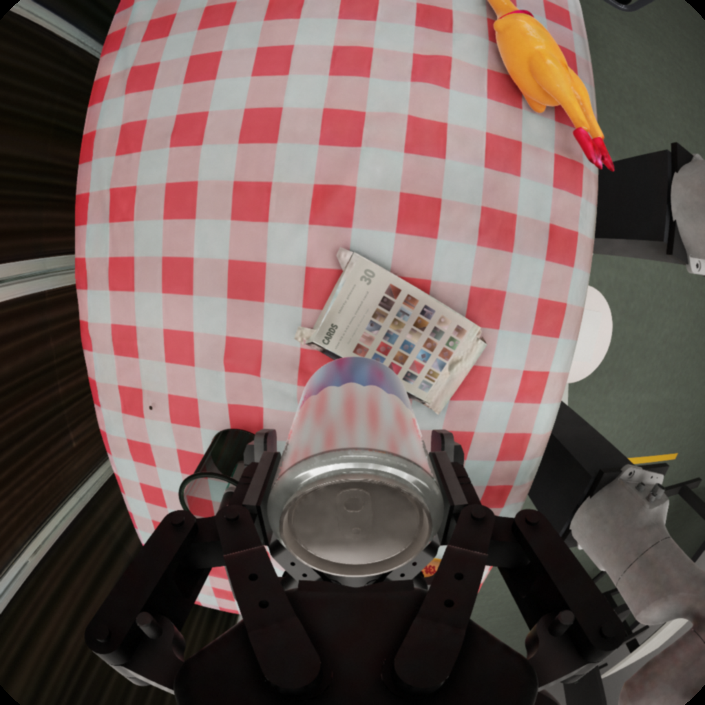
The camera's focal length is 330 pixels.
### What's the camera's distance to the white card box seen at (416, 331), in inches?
approximately 12.5 in

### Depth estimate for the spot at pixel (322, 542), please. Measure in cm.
approximately 11.0 cm

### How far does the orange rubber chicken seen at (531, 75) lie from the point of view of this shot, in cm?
approximately 20.3 cm

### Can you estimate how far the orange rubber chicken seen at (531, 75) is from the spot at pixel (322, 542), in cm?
approximately 38.6 cm

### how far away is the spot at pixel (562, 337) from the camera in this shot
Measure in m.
approximately 0.328 m

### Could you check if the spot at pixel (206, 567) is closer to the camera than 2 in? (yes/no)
no

